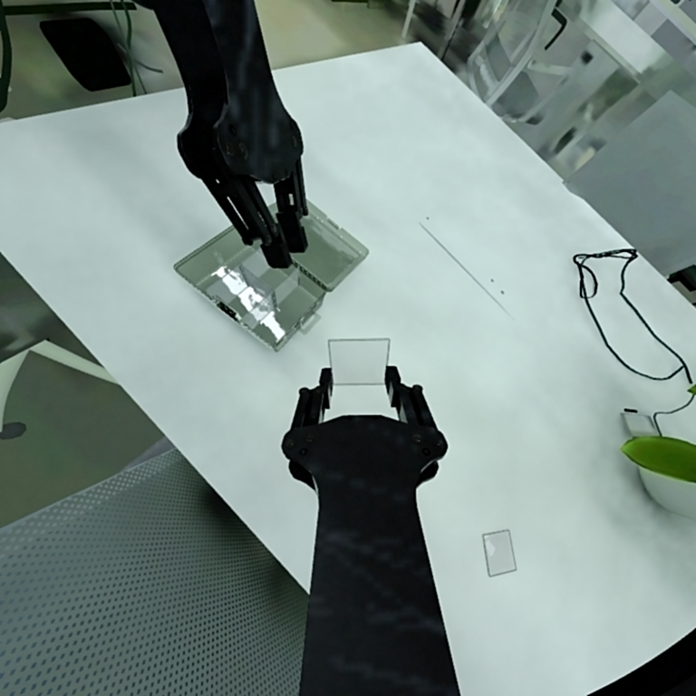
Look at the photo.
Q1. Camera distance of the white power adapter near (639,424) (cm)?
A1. 41.2 centimeters

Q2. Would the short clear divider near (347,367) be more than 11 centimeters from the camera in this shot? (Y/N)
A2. Y

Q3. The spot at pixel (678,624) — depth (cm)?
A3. 33.1 centimeters

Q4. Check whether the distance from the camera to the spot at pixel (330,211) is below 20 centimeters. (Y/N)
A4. N

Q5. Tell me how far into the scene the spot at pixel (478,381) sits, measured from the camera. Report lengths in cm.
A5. 36.3 centimeters

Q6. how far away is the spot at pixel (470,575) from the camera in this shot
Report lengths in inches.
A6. 10.9 inches

